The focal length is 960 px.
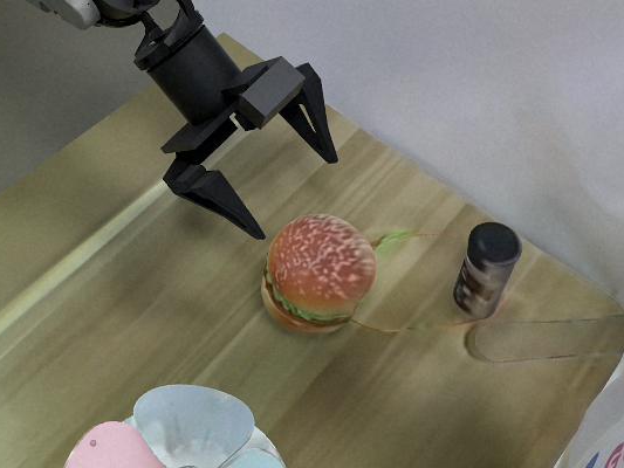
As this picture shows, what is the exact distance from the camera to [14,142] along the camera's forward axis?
1857 mm

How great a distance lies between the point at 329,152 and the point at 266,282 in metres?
0.138

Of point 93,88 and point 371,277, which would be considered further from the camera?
point 93,88

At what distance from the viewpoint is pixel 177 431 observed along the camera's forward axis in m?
0.597

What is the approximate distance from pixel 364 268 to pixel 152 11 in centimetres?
142.4

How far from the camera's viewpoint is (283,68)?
2.167 ft

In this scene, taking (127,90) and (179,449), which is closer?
(179,449)

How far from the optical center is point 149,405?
603mm

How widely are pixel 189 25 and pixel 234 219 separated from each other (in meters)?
0.157

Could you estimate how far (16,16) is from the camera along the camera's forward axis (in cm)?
203.9

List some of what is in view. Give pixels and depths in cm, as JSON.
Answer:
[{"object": "burger", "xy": [296, 270], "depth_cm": 80.9}, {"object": "black capped spice jar", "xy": [478, 295], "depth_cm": 85.5}]

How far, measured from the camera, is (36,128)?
188.2 centimetres

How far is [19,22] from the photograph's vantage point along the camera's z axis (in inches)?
79.92

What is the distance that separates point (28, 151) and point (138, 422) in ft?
4.446

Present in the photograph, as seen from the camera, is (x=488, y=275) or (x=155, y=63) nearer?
(x=155, y=63)

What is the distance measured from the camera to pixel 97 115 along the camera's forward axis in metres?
1.915

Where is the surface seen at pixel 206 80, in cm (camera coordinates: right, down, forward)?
(-7.8, -11.4, 70.9)

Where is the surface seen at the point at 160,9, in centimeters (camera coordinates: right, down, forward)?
(-33.0, -49.0, 209.4)
